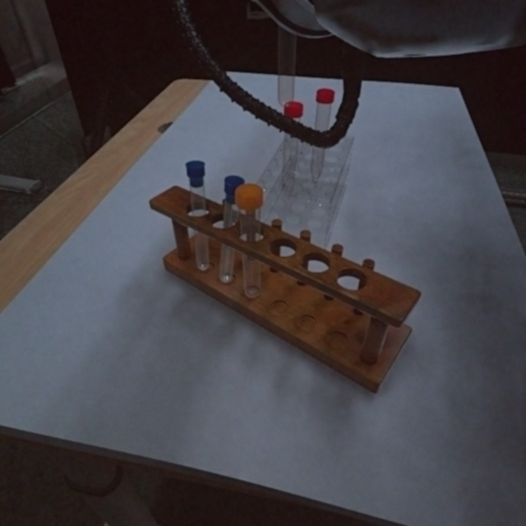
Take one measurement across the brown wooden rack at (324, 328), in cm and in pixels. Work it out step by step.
Physical span ≈ 25.1 cm
Edges: (154, 197), (405, 345)
Span in pixels = √((405 − 154)² + (345 − 197)²) = 291 px
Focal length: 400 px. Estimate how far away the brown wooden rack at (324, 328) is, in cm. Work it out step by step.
Depth = focal length × physical span ÷ span in pixels = 400 × 25.1 ÷ 291 = 34.5 cm
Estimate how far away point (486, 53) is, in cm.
138.4
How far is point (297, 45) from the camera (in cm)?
152.2
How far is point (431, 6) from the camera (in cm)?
8.1
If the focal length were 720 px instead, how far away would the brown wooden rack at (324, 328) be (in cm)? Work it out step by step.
Depth = focal length × physical span ÷ span in pixels = 720 × 25.1 ÷ 291 = 62.1 cm
